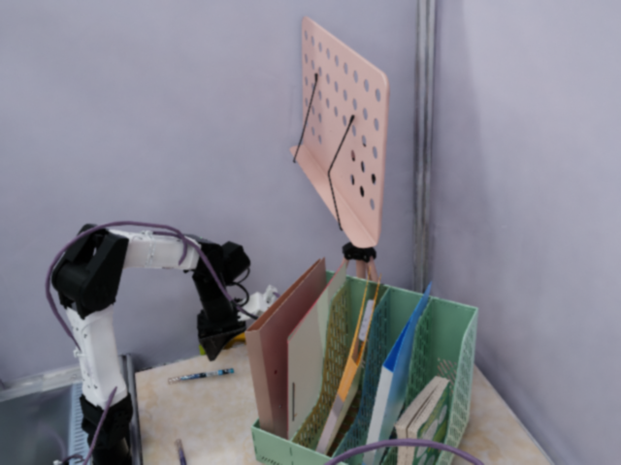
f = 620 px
Depth check: is the pink stand at [337, 185] in front of the spot at pixel [569, 2] from the camera's point of view?
no
Judge whether the spot at pixel [265, 428] lies more than 80 inches away from the camera.
no
what is distance of the orange folder at [330, 434] to the camera
Answer in inches.
40.1
Tell me the distance from the viewpoint to the spot at pixel [445, 306]. Answer in inches.
42.9
Which of these is closer to the viewer: the spot at pixel [219, 176] or the spot at pixel [491, 16]?
spot at pixel [491, 16]
Depth reading at the spot at pixel [327, 451] in inches?
45.2
depth of the spot at pixel [310, 201]
Answer in inches.
54.7
How much distance lies between the pink stand at [337, 185] and the orange folder at [330, 434], point to point in inches?
16.7
